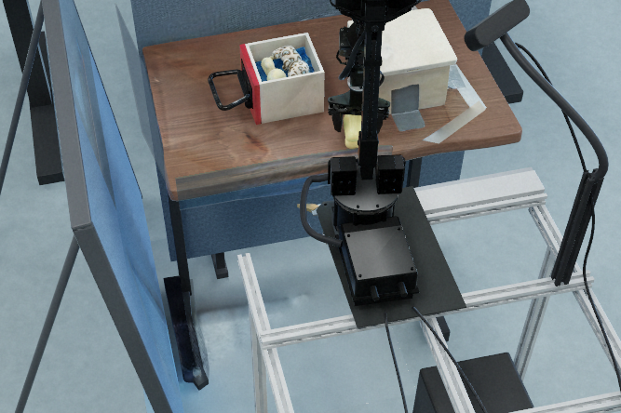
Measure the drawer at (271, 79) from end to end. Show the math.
Physical size ≈ 19.9 cm
Edge pixels: (211, 91), (323, 70)
Size in the image = √((323 − 211)² + (91 − 70)²) = 114 px
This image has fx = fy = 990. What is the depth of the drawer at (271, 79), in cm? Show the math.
Distance from the camera = focal length × physical size / size in the image = 990 × 19.9 / 114 = 172.8 cm
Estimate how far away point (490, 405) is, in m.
1.623
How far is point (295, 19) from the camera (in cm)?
188.8
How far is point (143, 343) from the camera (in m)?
1.744
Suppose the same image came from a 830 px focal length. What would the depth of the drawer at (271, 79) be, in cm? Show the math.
Distance from the camera = focal length × physical size / size in the image = 830 × 19.9 / 114 = 144.9 cm
